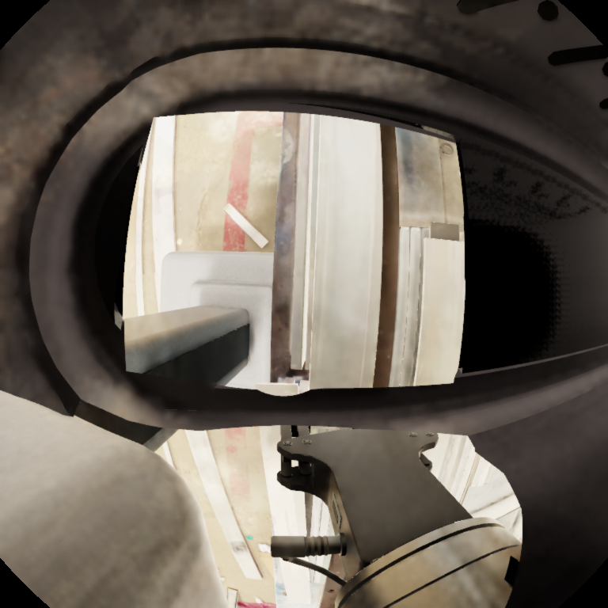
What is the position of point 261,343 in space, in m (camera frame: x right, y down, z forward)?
(-0.117, 0.108, 0.742)

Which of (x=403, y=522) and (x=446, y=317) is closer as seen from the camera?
(x=403, y=522)

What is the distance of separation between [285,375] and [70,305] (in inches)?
10.68

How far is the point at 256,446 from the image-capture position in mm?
1137

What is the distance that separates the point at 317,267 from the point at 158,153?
1.361m

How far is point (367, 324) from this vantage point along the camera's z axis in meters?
0.189

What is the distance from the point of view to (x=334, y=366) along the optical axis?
191 millimetres

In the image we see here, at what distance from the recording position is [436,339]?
0.214 meters

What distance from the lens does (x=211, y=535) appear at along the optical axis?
123.3cm

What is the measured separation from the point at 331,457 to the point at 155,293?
48.93 inches

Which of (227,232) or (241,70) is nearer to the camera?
(241,70)

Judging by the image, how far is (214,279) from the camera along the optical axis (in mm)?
784

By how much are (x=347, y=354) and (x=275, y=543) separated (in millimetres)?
139

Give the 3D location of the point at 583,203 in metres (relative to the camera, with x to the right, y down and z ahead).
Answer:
(0.031, -0.011, 0.017)

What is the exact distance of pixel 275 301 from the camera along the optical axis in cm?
27.1

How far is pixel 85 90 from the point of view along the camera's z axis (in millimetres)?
10

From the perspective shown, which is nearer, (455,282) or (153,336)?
(455,282)

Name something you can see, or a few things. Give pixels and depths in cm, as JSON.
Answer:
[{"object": "grey metal strip", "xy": [438, 229], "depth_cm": 21.2}, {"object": "silver metal strip", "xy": [358, 258], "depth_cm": 18.6}, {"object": "bar", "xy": [408, 355], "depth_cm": 23.2}]
